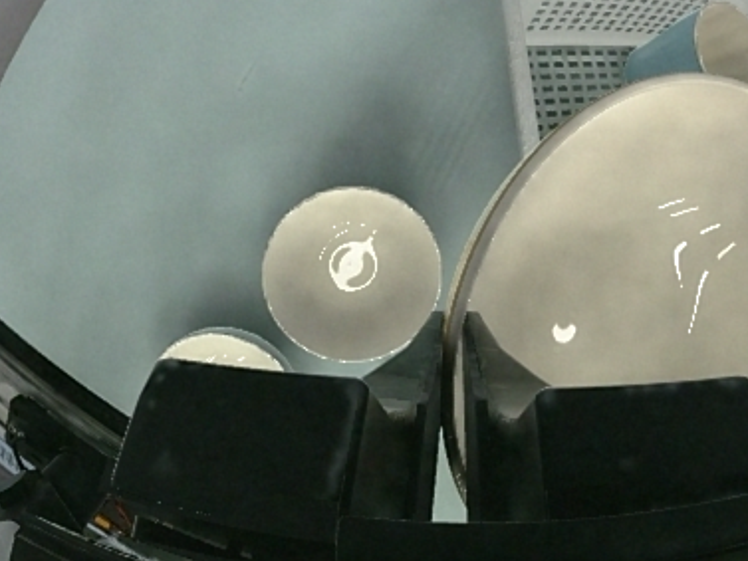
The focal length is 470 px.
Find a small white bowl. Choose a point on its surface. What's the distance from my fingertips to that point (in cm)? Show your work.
Where the fingertips would meet: at (453, 309), depth ≈ 14.3 cm
Small white bowl: at (332, 254), depth ≈ 35.1 cm
Ahead = object depth - fingertip depth = 35.1 - 14.3 = 20.8 cm
Right of the fingertips ≈ -8.6 cm
Down from the fingertips ≈ -1.2 cm
Distance = √(ahead² + right² + down²) = √(20.8² + (-8.6)² + (-1.2)²) = 22.5 cm
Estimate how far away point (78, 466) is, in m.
0.30
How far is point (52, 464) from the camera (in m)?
0.28
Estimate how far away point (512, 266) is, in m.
0.18
